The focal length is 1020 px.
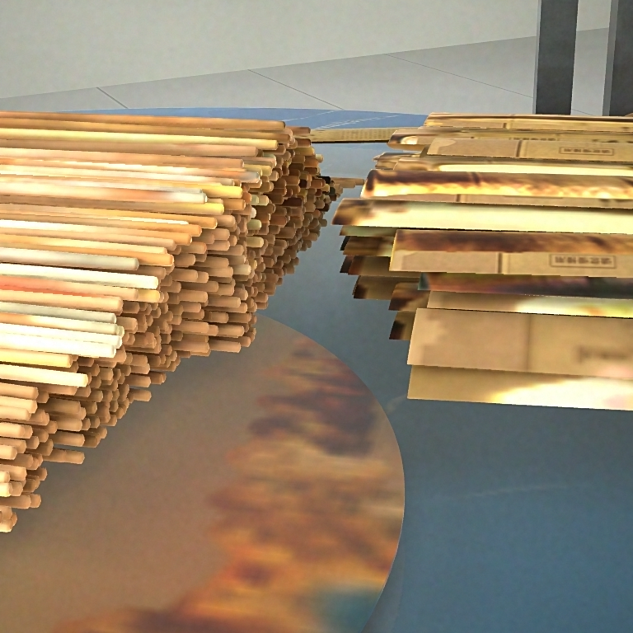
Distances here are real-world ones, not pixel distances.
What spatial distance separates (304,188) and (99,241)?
0.489ft

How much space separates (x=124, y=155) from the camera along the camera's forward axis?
0.459m

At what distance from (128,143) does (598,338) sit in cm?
23.5

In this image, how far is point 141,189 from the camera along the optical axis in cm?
42.0

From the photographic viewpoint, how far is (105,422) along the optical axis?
1.247 ft

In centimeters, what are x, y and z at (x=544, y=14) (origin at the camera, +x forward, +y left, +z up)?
(128.9, -28.7, 38.1)

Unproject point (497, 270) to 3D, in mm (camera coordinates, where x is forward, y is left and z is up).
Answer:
(419, -74, 19)

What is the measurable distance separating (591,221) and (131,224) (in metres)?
0.197

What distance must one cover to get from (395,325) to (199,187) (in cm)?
10.5

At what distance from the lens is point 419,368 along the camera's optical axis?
0.402 m

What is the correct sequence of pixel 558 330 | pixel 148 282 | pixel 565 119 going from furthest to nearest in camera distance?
pixel 565 119
pixel 558 330
pixel 148 282

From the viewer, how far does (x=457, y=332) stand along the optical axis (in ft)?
1.338

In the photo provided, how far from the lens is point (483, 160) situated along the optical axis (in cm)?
52.0

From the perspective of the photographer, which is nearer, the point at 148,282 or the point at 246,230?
the point at 148,282

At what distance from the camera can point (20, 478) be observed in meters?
0.332

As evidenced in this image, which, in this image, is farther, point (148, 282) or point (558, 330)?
point (558, 330)

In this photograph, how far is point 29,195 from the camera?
0.435m

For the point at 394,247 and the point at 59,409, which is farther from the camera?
the point at 394,247

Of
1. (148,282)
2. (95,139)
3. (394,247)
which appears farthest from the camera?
(95,139)

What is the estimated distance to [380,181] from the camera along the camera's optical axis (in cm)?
48.2

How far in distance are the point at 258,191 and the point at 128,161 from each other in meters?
0.059

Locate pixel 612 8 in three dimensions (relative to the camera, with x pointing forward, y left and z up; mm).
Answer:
(1323, -383, 398)

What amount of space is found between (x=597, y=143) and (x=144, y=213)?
0.781 ft
